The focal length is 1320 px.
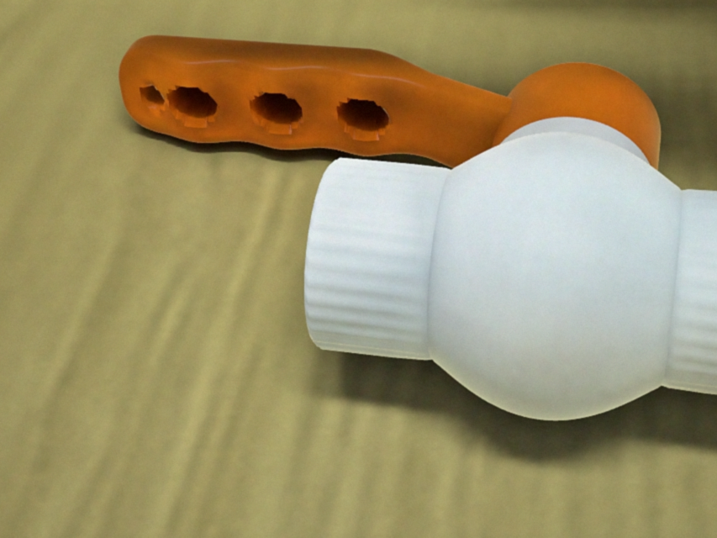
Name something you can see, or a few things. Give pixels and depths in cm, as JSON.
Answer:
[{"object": "white ball valve", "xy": [462, 278], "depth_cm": 18.1}]

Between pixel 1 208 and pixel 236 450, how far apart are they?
0.226 feet

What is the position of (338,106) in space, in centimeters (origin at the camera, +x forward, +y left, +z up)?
(23.2, 0.4, 2.9)

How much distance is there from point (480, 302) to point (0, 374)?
0.279ft

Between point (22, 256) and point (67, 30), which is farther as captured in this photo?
point (67, 30)

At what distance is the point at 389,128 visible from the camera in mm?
231

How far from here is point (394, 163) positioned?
0.651 feet

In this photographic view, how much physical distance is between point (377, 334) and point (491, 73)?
0.267 feet

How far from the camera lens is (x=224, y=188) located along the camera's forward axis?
0.239 m

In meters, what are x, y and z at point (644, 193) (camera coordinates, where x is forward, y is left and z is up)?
(0.181, -0.039, 0.010)

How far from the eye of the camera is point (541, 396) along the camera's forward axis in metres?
0.183

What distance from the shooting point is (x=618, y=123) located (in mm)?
205

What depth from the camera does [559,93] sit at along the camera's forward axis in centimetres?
20.9

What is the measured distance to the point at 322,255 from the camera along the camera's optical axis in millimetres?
188

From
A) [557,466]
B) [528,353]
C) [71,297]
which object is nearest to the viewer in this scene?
[528,353]

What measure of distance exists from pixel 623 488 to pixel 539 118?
5.8cm

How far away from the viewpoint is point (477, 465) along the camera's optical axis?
201mm

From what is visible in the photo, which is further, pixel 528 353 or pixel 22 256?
pixel 22 256
